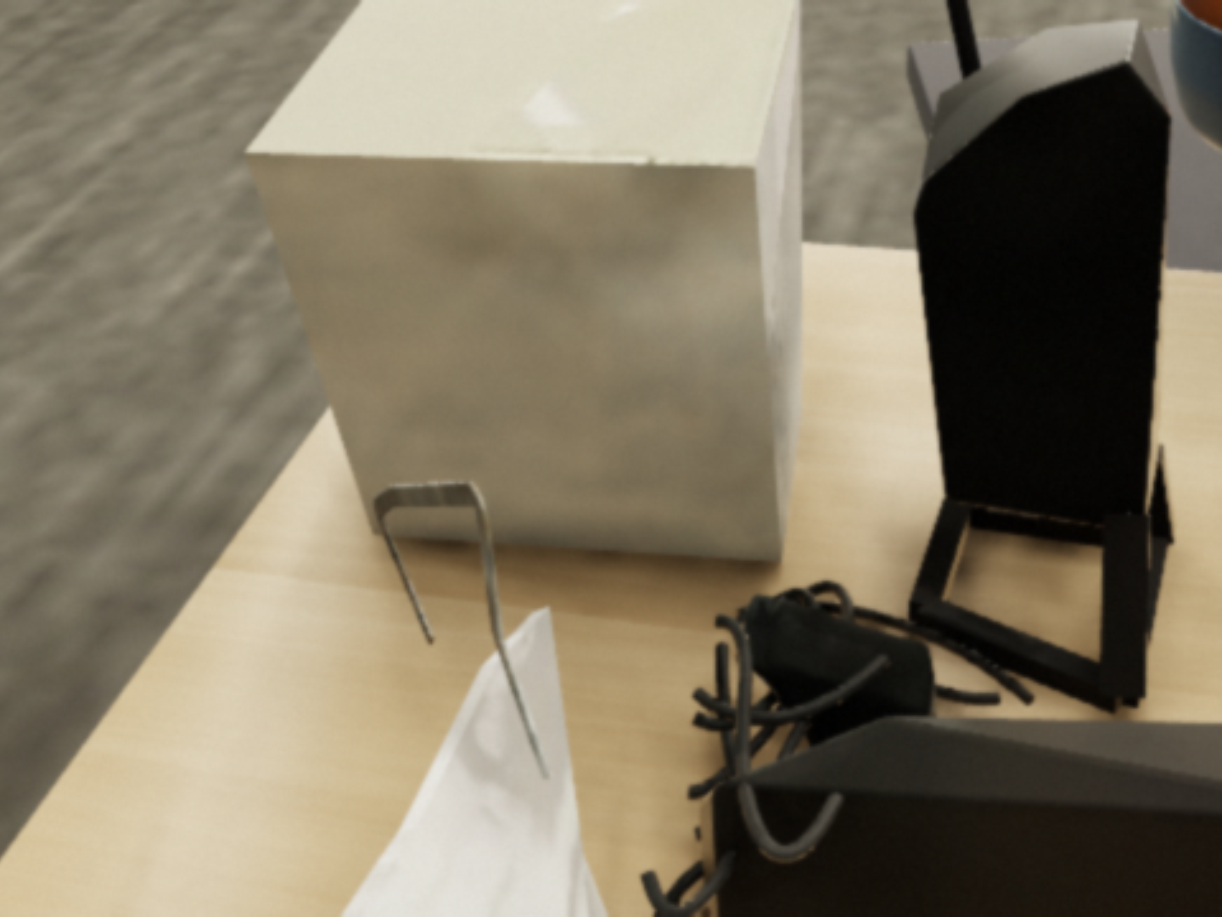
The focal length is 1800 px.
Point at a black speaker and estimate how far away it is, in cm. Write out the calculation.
Position in the image: (1050, 357)
Edges: (1040, 684), (1049, 28)
Size in the image = √((1049 − 1040)² + (684 − 28)²) = 656 px
Physical size ≈ 17.6 cm
Depth = focal length × physical size ÷ size in the image = 1800 × 17.6 ÷ 656 = 48.3 cm
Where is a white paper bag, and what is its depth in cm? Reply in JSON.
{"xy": [446, 854], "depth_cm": 35.0}
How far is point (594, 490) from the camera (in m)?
0.537
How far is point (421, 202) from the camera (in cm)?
46.0
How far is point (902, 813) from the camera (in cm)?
39.9
